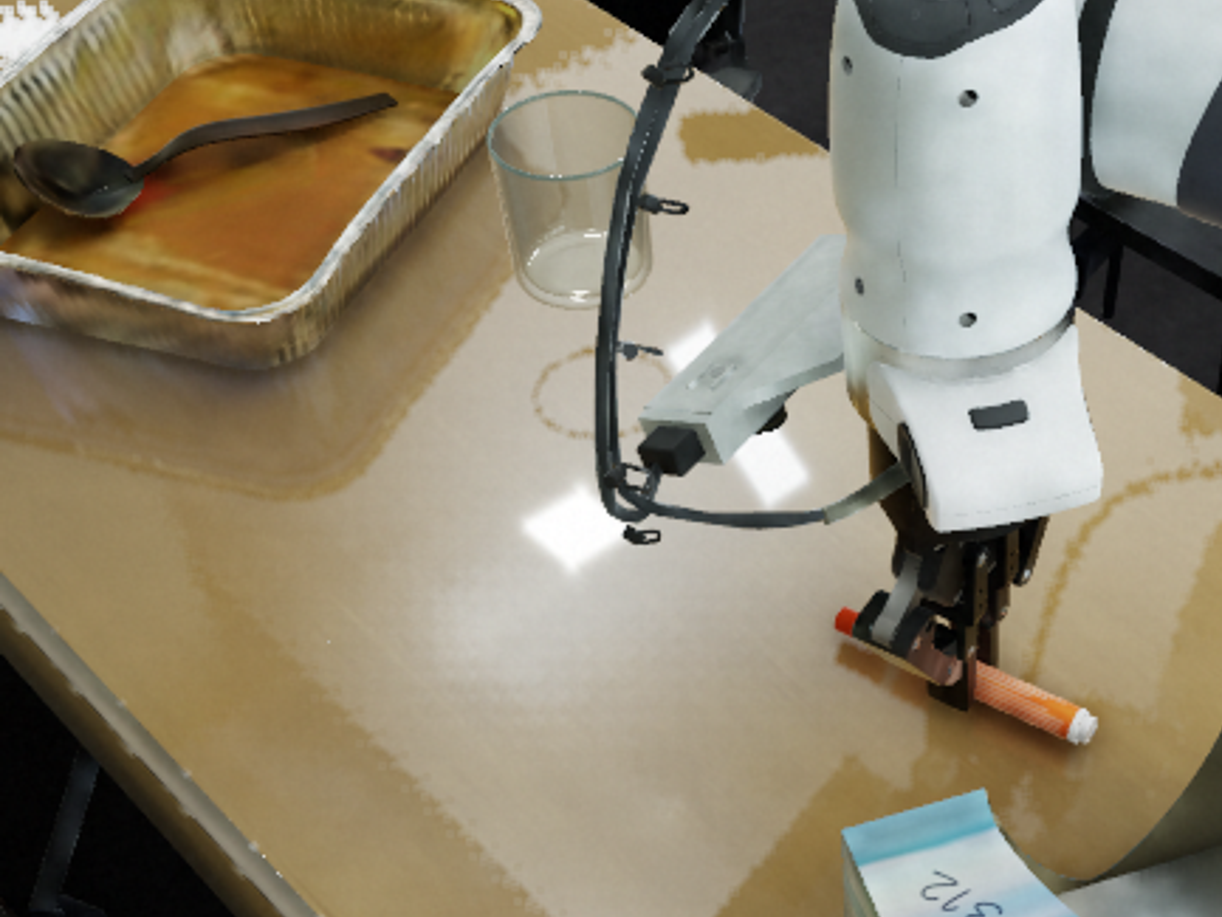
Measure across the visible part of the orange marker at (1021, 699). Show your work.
Real span ~ 5.8 cm
Opposite edges: (976, 679), (1094, 733)
Apparent span = sqrt((1094 - 976)**2 + (733 - 679)**2) = 130 px
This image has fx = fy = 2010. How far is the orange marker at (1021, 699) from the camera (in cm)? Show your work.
Depth = focal length * real span / apparent span = 2010 * 5.8 / 130 = 89.7 cm
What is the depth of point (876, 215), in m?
0.682
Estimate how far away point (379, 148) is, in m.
1.195
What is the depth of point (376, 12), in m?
1.221
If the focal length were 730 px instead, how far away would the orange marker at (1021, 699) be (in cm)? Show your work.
Depth = focal length * real span / apparent span = 730 * 5.8 / 130 = 32.6 cm
